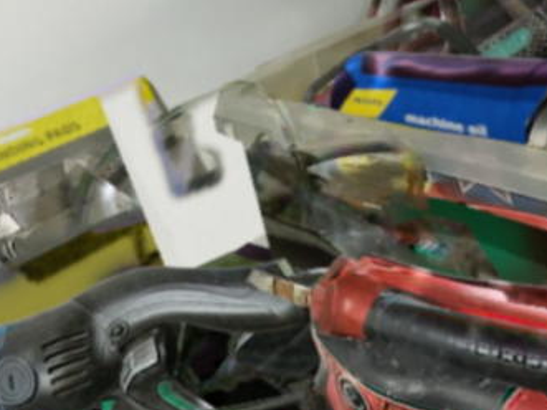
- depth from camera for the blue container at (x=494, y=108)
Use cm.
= 32.3
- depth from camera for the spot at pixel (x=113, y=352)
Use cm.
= 30.3
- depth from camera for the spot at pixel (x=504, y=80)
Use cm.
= 32.4
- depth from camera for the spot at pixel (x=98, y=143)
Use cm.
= 44.1
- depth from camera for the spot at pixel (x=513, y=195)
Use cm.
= 27.5
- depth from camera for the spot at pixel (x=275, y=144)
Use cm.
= 37.6
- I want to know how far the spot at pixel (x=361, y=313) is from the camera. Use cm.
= 25.5
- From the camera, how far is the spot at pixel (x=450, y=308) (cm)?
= 26.0
